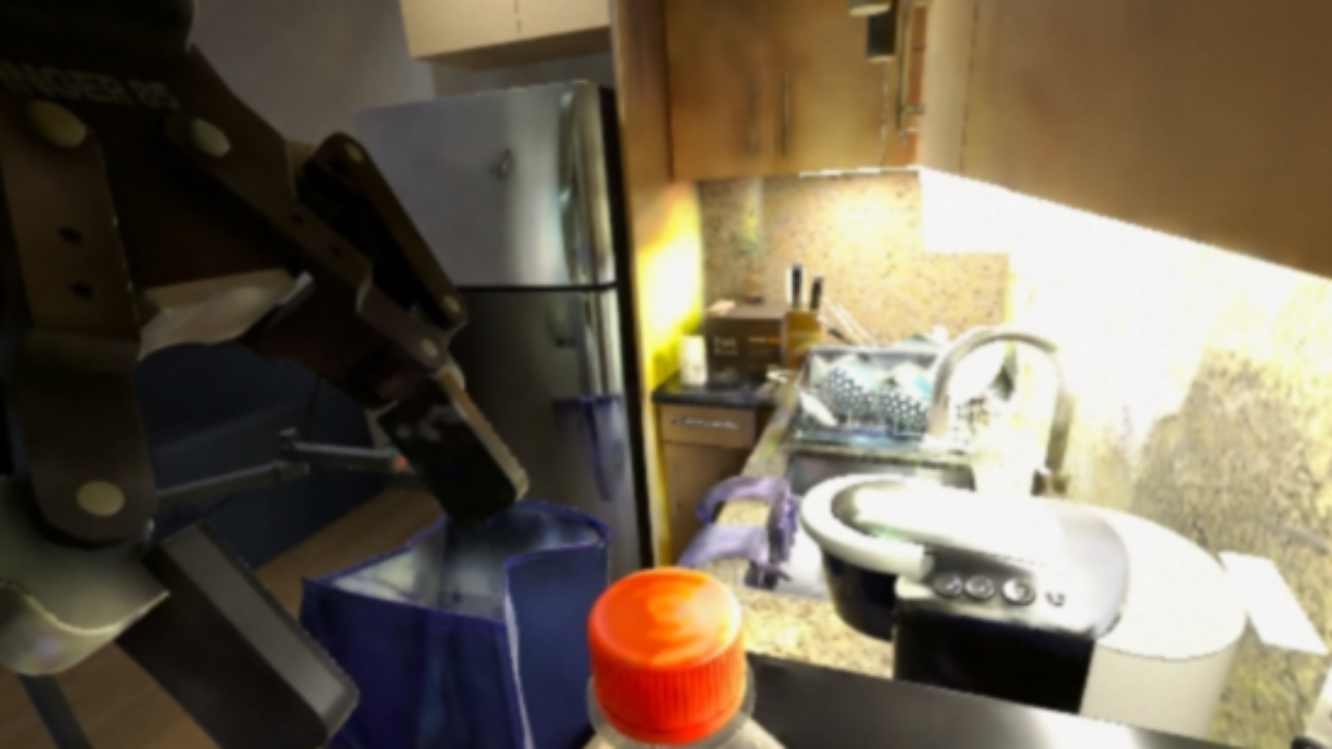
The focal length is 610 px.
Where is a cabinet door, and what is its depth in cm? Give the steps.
Position in the image: (727, 15)
Edge pixels: (669, 75), (770, 75)
Apparent size = 770 - 669 = 101 px
Actual size ≈ 28.8 cm
Depth = focal length · actual size / apparent size = 610 · 28.8 / 101 = 173.9 cm
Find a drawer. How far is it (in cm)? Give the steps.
Position in the image: (720, 429)
Edge pixels: (661, 423), (755, 430)
Apparent size = √((755 - 661)² + (430 - 423)²) = 94 px
Actual size ≈ 28.9 cm
Depth = focal length · actual size / apparent size = 610 · 28.9 / 94 = 187.5 cm
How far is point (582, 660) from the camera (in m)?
0.830
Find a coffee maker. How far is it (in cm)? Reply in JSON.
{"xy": [1022, 584], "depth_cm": 42.6}
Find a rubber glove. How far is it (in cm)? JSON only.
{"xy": [783, 511], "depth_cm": 118.8}
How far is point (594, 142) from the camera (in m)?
1.530
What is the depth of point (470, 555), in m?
0.959
